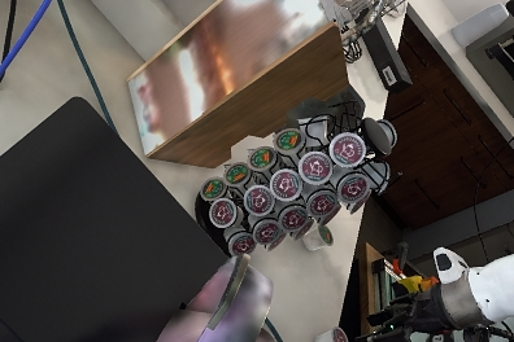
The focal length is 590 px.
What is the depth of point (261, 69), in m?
0.862
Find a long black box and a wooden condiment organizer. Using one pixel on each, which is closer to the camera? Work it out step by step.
Long black box: at (392, 74), depth ≈ 200.6 cm
Wooden condiment organizer: at (209, 100), depth ≈ 93.1 cm
Comparison: 93.1 < 200.6
Closer to the camera: wooden condiment organizer
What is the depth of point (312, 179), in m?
0.870
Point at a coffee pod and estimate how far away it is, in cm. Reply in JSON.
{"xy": [293, 223], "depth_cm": 93.4}
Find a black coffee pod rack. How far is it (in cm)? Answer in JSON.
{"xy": [374, 134], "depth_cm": 87.4}
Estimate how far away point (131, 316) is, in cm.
43.6
